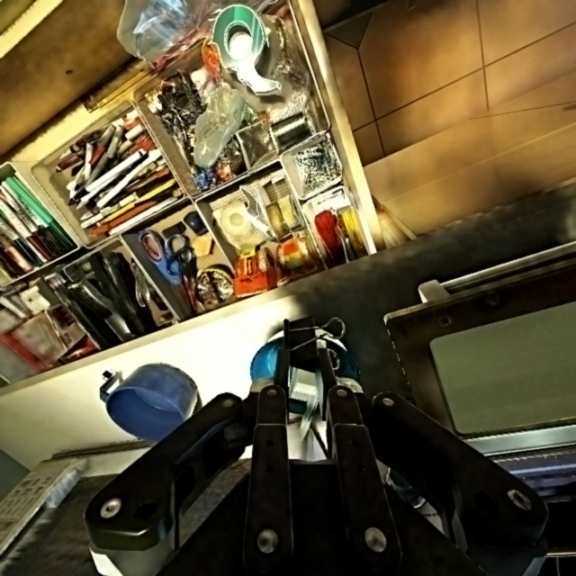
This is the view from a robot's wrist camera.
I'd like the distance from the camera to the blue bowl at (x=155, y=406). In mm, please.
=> 405 millimeters
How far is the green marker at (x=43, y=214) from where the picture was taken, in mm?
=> 462 millimeters
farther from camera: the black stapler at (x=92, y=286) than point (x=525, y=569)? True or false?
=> True
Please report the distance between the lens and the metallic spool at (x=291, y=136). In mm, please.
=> 356 millimeters
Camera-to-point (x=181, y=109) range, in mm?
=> 377 millimeters
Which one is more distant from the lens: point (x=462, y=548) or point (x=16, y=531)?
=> Point (x=16, y=531)
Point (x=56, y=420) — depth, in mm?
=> 464 millimeters
